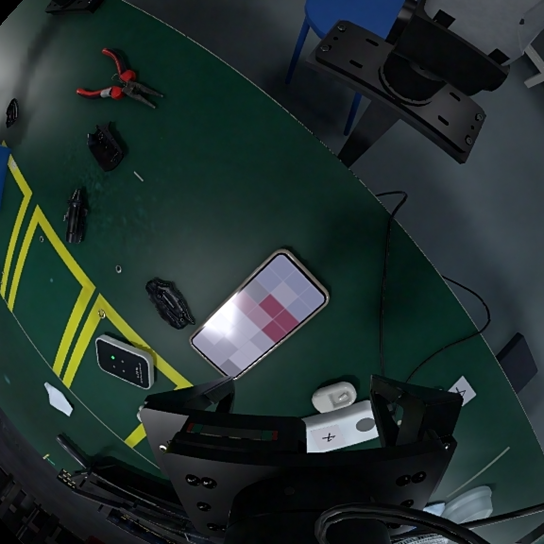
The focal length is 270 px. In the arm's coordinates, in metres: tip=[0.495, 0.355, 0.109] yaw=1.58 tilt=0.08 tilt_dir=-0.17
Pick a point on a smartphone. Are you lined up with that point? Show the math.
Smartphone: pixel (248, 322)
Where the gripper would land: (303, 319)
Gap right in the image ≈ -0.061 m
Gap up in the image ≈ -0.004 m
Image right, in the arm's axes = (cos(yaw), sin(yaw)) = (cos(1.58), sin(1.58)) = (-0.009, 1.000)
Image up, in the arm's axes = (-sin(yaw), cos(yaw)) = (-1.000, -0.009)
Move = gap right × image right + gap up × image up = -0.061 × (-0.009, 1.000) + (-0.004) × (-1.000, -0.009) = (0.005, -0.061) m
Target = tip + move = (0.495, 0.355) + (0.005, -0.061) = (0.500, 0.294) m
Length of the move = √(0.005² + (-0.061)²) = 0.061 m
Lined up (within 0.02 m)? 0.061 ≥ 0.02, so no
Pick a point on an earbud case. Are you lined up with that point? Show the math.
Earbud case: pixel (327, 394)
Where the gripper would land: (303, 319)
Gap right in the image ≈ 0.030 m
Gap up in the image ≈ -0.098 m
Image right, in the arm's axes = (cos(yaw), sin(yaw)) = (cos(1.58), sin(1.58)) = (-0.009, 1.000)
Image up, in the arm's axes = (-sin(yaw), cos(yaw)) = (-1.000, -0.009)
Move = gap right × image right + gap up × image up = 0.030 × (-0.009, 1.000) + (-0.098) × (-1.000, -0.009) = (0.098, 0.031) m
Target = tip + move = (0.495, 0.355) + (0.098, 0.031) = (0.593, 0.386) m
Length of the move = √(0.098² + 0.031²) = 0.103 m
Lined up (within 0.02 m)? 0.103 ≥ 0.02, so no
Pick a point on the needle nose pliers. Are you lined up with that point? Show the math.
Needle nose pliers: pixel (127, 74)
Where the gripper would land: (303, 319)
Gap right in the image ≈ -0.224 m
Gap up in the image ≈ 0.314 m
Image right, in the arm's axes = (cos(yaw), sin(yaw)) = (cos(1.58), sin(1.58)) = (-0.009, 1.000)
Image up, in the arm's axes = (-sin(yaw), cos(yaw)) = (-1.000, -0.009)
Move = gap right × image right + gap up × image up = -0.224 × (-0.009, 1.000) + 0.314 × (-1.000, -0.009) = (-0.312, -0.227) m
Target = tip + move = (0.495, 0.355) + (-0.312, -0.227) = (0.183, 0.128) m
Length of the move = √((-0.312)² + (-0.227)²) = 0.386 m
Lined up (within 0.02 m)? 0.386 ≥ 0.02, so no
